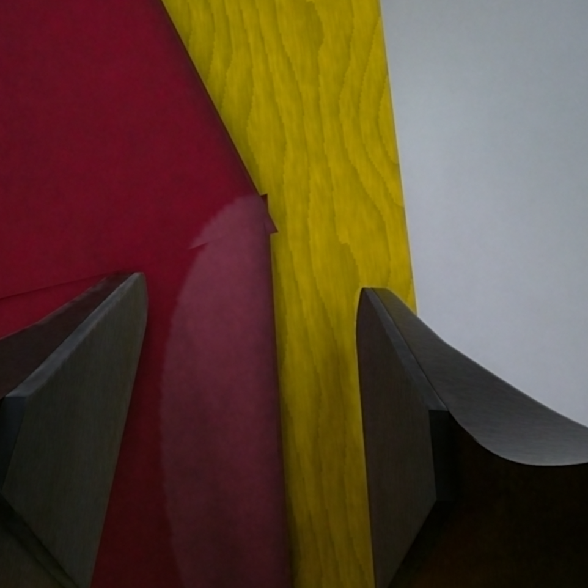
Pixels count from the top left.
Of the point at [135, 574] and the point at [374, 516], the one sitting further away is the point at [135, 574].
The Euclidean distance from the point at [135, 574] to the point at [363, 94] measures thirteen centimetres.
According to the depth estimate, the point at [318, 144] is nineteen centimetres from the camera.
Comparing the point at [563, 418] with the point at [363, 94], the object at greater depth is the point at [363, 94].
